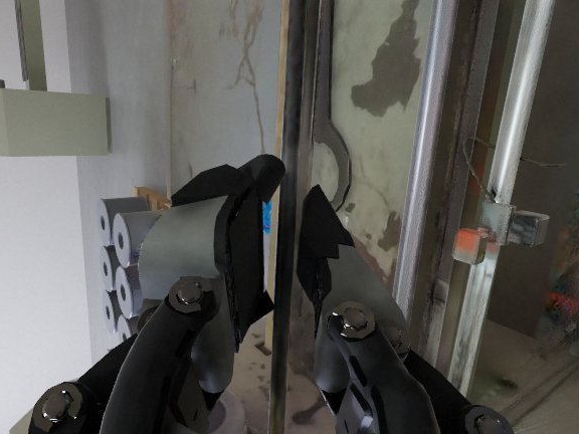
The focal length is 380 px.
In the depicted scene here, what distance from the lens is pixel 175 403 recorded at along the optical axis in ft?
0.22

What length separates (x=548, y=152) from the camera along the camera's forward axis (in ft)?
2.67

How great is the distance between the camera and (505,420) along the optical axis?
0.253 ft

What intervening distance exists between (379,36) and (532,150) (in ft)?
1.72

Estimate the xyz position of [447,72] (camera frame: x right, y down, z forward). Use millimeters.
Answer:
(158, -145, 396)

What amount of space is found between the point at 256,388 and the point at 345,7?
60.0 centimetres

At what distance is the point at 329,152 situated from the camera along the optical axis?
587 millimetres

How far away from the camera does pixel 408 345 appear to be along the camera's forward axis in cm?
8.7

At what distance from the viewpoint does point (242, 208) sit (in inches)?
3.54

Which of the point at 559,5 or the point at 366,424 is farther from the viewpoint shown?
the point at 559,5

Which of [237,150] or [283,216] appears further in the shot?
[237,150]

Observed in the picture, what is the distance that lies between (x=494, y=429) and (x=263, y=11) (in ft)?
6.37

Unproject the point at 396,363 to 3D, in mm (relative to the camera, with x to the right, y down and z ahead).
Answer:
(20, 28, 75)

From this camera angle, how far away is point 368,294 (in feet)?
0.32

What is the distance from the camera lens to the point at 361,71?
525mm

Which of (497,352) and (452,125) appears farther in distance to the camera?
(497,352)

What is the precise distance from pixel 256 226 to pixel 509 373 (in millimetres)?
813
